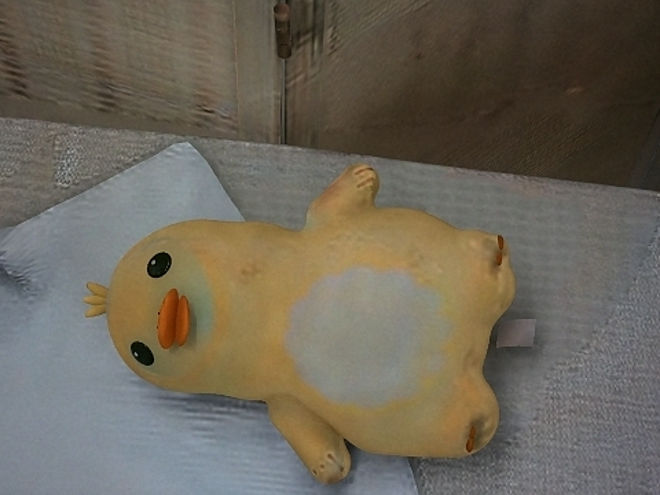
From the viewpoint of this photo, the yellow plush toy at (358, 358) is 25.9 inches away.
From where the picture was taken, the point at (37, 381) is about 29.1 inches away.
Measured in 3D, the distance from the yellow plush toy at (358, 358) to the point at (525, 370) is 5.4 inches.
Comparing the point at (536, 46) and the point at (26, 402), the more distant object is the point at (536, 46).
